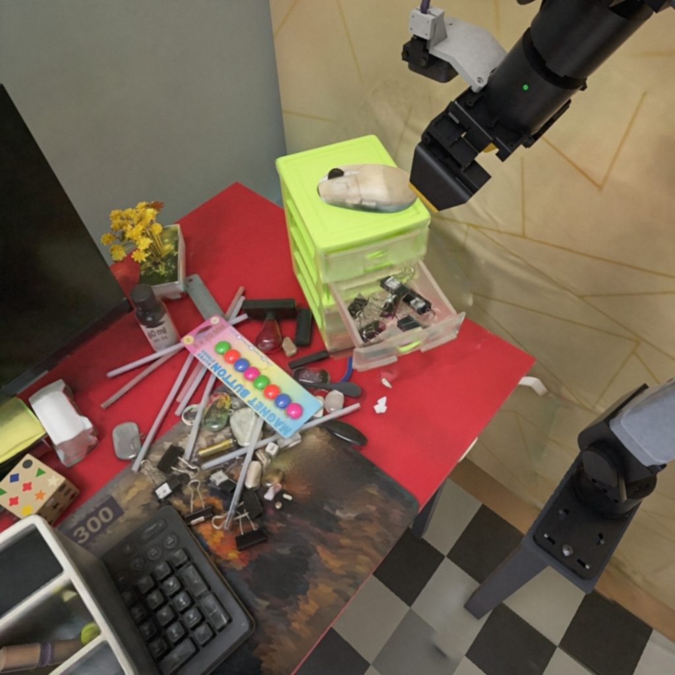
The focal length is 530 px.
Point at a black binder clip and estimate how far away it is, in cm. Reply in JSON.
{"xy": [190, 518], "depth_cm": 59.4}
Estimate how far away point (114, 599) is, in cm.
49.9
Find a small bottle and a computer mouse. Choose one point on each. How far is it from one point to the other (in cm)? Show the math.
Small bottle: pixel (159, 340), depth: about 71.2 cm
Computer mouse: pixel (364, 178), depth: about 57.9 cm
Gap in the image plane: about 32.4 cm
Depth gap = 71.2 - 57.9 = 13.3 cm
Distance = sqrt(gap in the image plane^2 + depth gap^2) = sqrt(32.4^2 + 13.3^2) = 35.0 cm
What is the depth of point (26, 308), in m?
0.557
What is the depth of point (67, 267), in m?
0.571
